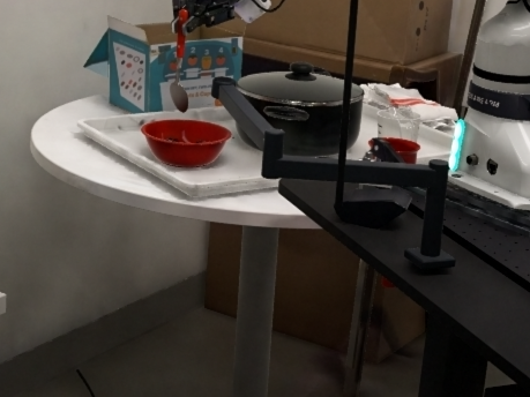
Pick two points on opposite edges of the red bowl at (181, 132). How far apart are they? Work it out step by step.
Real span ≈ 13.7 cm
Edges: (147, 143), (225, 143)
Apparent span = 225 − 147 = 78 px
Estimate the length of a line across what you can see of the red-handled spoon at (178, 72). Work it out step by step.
Real span ≈ 15.8 cm
Edges: (178, 24), (178, 109)
Apparent span = 109 − 24 = 85 px
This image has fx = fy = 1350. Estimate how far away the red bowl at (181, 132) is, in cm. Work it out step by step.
Distance = focal length × real span / apparent span = 1350 × 13.7 / 78 = 237.1 cm
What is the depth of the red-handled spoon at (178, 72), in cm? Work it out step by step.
Distance = focal length × real span / apparent span = 1350 × 15.8 / 85 = 250.9 cm
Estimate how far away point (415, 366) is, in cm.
344.3
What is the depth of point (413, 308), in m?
3.573
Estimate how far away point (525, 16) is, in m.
1.927
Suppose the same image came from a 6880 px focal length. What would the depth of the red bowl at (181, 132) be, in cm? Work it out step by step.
Distance = focal length × real span / apparent span = 6880 × 13.7 / 78 = 1208.4 cm
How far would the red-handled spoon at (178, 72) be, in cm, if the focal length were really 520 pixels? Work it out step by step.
Distance = focal length × real span / apparent span = 520 × 15.8 / 85 = 96.7 cm
